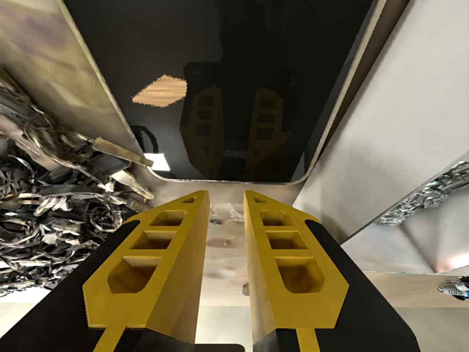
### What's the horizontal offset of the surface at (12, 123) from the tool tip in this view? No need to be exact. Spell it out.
Ten centimetres left.

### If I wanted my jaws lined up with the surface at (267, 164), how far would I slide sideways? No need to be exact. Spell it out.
Two centimetres right.

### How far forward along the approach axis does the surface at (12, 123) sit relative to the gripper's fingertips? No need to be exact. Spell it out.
One centimetre.

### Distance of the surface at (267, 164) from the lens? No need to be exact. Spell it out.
Eight centimetres.

